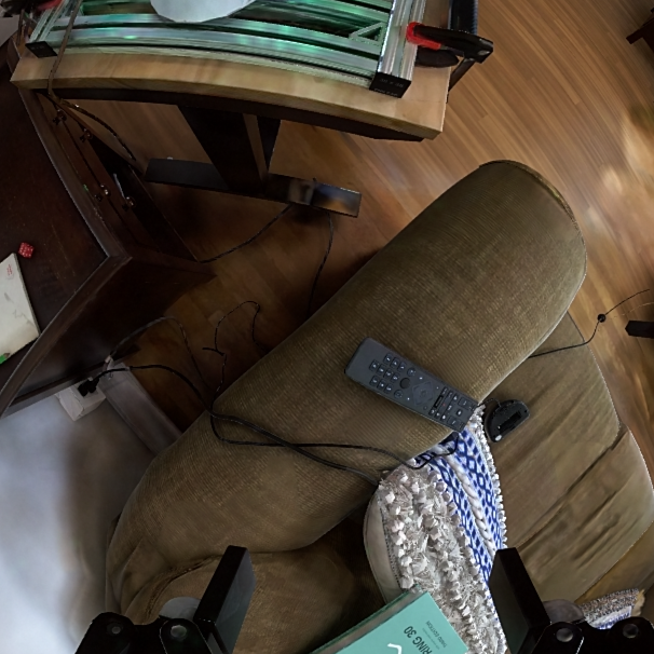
wrist camera vertical offset from the gripper's centerline to the teal book at column 411, row 637
A: down: 34 centimeters
B: up: 34 centimeters
Answer: A
What's the left-right separation from the fingertips to the black cable at column 274, row 437?
A: left: 11 centimeters
B: right: 11 centimeters
Answer: A
The teal book at column 411, row 637 sideways from the fingers: how far?
A: right: 5 centimeters
B: left: 5 centimeters
Answer: A
In the left-right direction, how far is the spot at pixel column 315, row 449 from the fingers?
A: left: 6 centimeters
B: right: 6 centimeters
Answer: A
do i go right to grab the spot at pixel column 425, row 628?
A: Yes
B: No
Answer: A
Give the vertical distance between the gripper's pointing direction and the spot at pixel column 425, row 628 in the hand-mounted camera view.
A: down: 34 centimeters
B: up: 34 centimeters
Answer: A
Looking down the gripper's axis, how far ahead of the tips is the black cable at column 274, row 437?
A: 25 centimeters
B: 53 centimeters
Answer: A
Forward distance along the tool axis, fingertips to the teal book at column 411, row 637?
A: 17 centimeters
B: 27 centimeters
Answer: A
